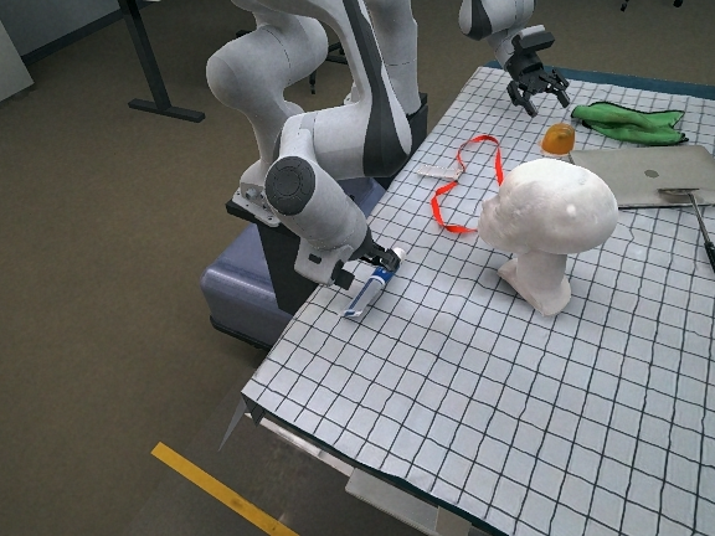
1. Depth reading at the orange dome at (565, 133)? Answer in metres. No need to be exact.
Around 1.2 meters.
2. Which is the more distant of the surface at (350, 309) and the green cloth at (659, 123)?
The green cloth at (659, 123).
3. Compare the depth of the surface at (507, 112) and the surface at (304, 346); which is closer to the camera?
The surface at (304, 346).
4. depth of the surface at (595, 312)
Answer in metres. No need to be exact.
Around 0.9 meters.
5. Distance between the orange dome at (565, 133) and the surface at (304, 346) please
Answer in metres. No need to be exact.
Around 0.8 meters.
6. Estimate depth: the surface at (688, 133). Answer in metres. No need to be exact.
Around 1.3 meters.
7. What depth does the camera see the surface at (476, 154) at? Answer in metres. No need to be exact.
Around 1.3 meters.
